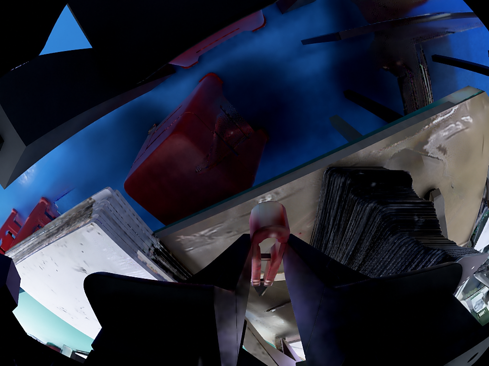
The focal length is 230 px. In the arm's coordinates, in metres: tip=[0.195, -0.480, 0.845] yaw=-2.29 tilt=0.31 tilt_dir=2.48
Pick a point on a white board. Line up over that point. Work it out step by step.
White board: at (37, 245)
Spot straight below the gripper: (246, 73)
Error right in the image ≈ -0.320 m
Error up in the image ≈ -0.118 m
Image right, in the arm's axes = (cos(yaw), sin(yaw)) = (cos(-2.29), sin(-2.29)) = (-0.659, -0.752)
Image up, in the arm's axes = (-sin(yaw), cos(yaw)) = (0.752, -0.659)
Move = error right * image right + error up * image up = -0.320 * (-0.659, -0.752) + (-0.118) * (0.752, -0.659) = (0.122, 0.318) m
New position = tip + move = (0.195, -0.480) + (0.122, 0.318) = (0.317, -0.162) m
Length of the move = sqrt(0.122^2 + 0.318^2) = 0.341 m
Lined up to begin with (within 0.02 m)? 0.341 >= 0.02, so no
